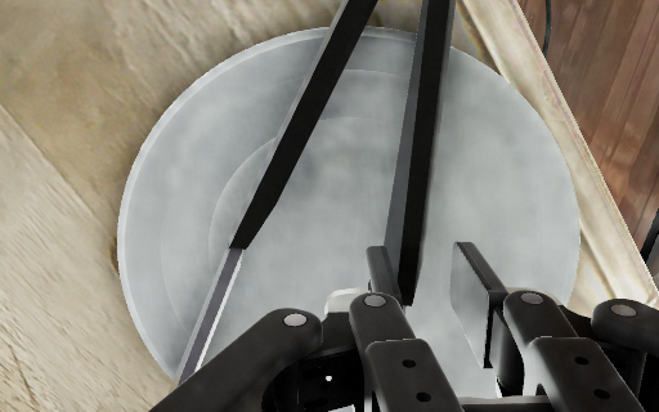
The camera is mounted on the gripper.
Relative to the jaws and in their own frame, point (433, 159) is 0 cm right, 4 cm up and 1 cm forward.
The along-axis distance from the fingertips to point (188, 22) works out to 4 cm.
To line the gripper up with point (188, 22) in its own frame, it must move 8 cm up.
